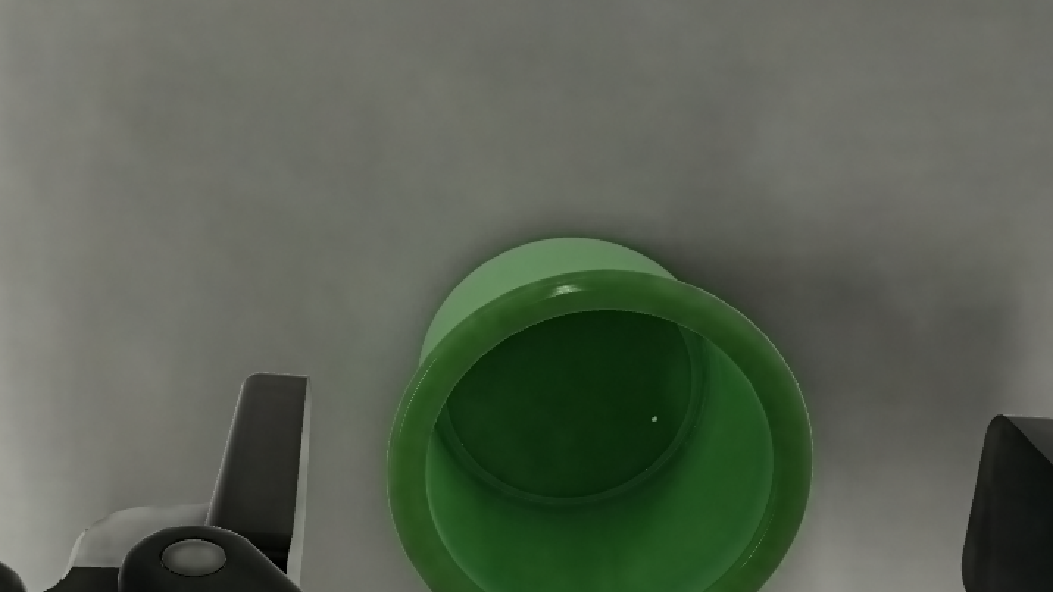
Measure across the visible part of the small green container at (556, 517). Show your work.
Real size: about 5.5 cm
Edge pixels: (416, 370), (785, 555)
Size in the image = sqrt((785 - 416)^2 + (555 - 370)^2) = 413 px
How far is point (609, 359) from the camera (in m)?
0.217
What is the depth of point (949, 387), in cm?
22.4
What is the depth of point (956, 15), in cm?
20.8
